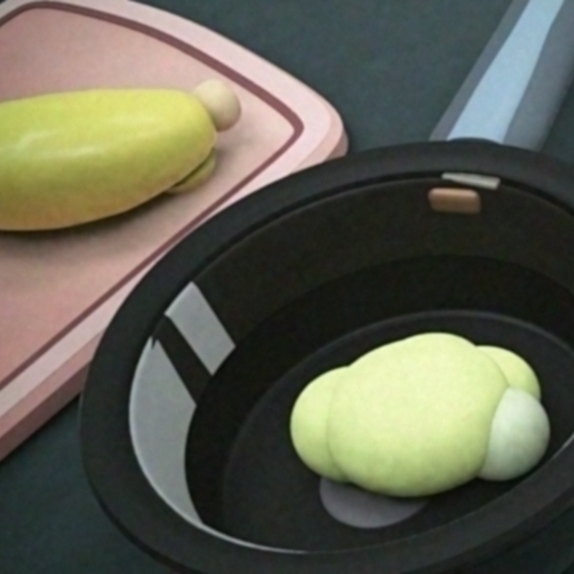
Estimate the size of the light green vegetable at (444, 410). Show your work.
Physical size ≈ 4.8 cm
Endpoints: (293, 440), (539, 392)
Size in pixels = √((539 − 293)² + (440 − 392)²) = 251 px
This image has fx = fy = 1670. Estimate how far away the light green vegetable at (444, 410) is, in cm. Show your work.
Distance from the camera = focal length × physical size ÷ size in pixels = 1670 × 4.8 ÷ 251 = 31.9 cm
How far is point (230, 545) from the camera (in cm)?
27.9
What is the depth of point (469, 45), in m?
0.434
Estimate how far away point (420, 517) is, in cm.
31.9
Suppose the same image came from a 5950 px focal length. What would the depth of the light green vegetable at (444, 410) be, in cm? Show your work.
Distance from the camera = focal length × physical size ÷ size in pixels = 5950 × 4.8 ÷ 251 = 113.8 cm
